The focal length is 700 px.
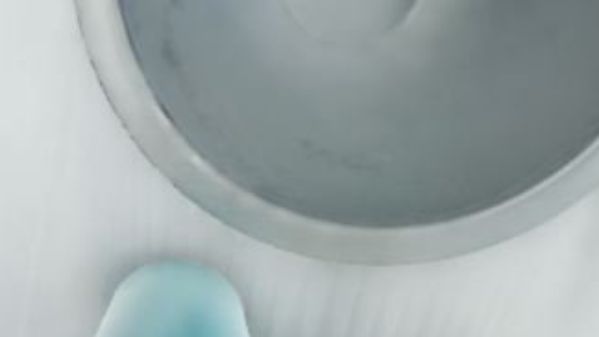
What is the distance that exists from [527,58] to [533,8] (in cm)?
1.6

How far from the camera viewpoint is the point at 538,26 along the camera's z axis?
230mm

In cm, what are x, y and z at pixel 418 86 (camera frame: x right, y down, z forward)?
(3.9, -2.7, 24.3)

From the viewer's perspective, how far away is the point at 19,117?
17.8 cm

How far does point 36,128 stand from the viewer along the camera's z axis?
7.06 inches

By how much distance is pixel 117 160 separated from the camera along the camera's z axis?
0.604ft

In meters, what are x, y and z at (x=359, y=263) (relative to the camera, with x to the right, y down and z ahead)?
(0.016, 0.027, 0.196)

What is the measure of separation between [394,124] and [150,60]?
8.7 centimetres

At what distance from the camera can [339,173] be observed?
22.1cm

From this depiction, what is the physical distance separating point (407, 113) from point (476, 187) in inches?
1.62

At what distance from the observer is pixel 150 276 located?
0.582ft

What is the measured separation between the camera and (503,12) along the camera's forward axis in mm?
238

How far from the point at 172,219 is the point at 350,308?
57mm

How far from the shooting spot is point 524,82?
8.98 inches

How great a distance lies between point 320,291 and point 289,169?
3.9 centimetres

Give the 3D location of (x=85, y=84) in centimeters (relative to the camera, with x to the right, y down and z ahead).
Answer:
(-5.6, -2.2, 17.9)

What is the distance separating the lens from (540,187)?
19.7cm
